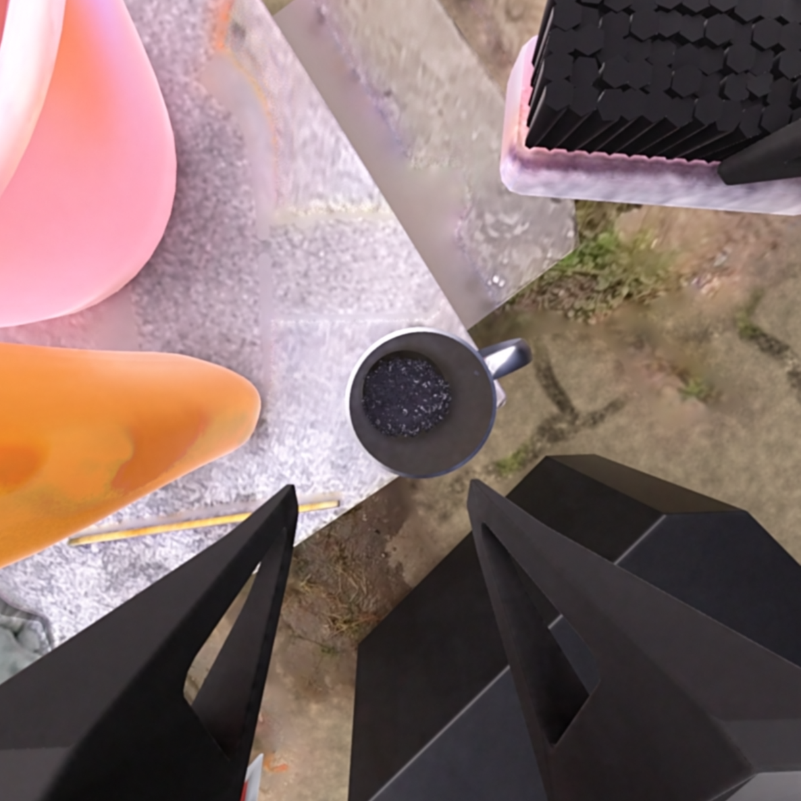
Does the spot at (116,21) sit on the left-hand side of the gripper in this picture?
yep
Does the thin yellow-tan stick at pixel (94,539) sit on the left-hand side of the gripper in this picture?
yep
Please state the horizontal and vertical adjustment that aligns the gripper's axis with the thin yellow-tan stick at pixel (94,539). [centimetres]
left 24.4 centimetres, down 13.8 centimetres
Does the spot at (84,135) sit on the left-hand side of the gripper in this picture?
yep
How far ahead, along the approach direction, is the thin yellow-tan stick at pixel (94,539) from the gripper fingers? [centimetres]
9.2 centimetres
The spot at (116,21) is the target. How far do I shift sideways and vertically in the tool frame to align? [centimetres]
left 13.3 centimetres, up 19.0 centimetres
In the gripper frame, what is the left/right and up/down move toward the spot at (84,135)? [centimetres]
left 13.9 centimetres, up 13.2 centimetres
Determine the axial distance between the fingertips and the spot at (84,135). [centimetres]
9.8 centimetres
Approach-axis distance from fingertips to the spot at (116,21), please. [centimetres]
13.8 centimetres
